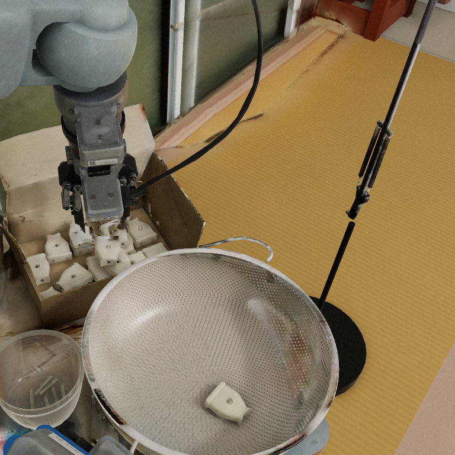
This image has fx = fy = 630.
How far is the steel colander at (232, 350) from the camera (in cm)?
73.5
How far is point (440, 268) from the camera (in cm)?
135.5
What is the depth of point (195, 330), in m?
0.82
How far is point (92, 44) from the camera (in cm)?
55.1
